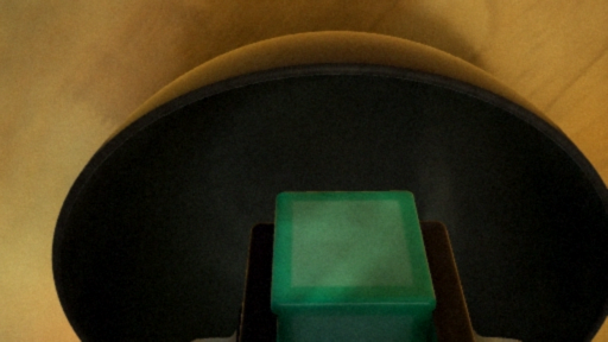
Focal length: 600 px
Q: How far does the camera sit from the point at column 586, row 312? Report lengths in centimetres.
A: 19.4 centimetres
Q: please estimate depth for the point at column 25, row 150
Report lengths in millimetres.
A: 236 millimetres
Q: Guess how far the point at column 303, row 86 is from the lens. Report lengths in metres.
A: 0.205 metres
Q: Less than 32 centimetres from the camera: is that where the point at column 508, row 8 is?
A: yes
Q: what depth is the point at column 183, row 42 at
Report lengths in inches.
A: 8.1 inches
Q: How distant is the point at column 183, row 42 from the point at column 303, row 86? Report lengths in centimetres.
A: 4.4 centimetres
